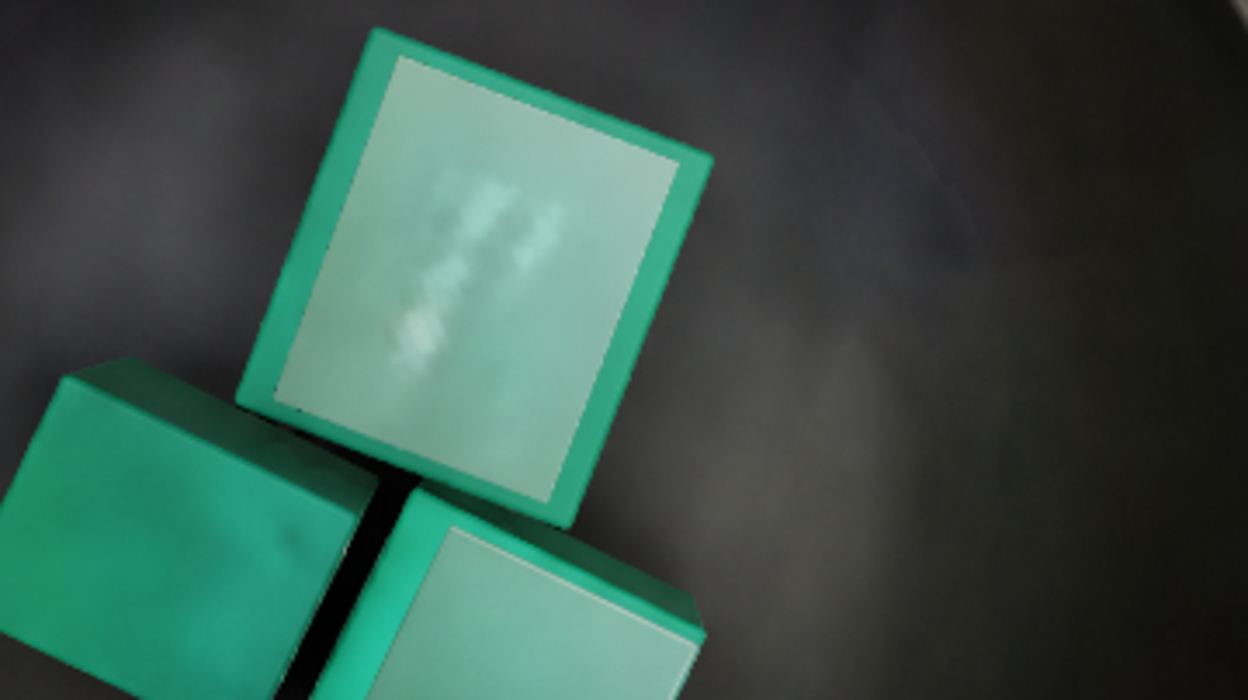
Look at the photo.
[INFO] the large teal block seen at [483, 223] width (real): 36 millimeters
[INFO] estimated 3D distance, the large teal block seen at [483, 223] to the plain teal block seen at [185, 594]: 46 millimeters
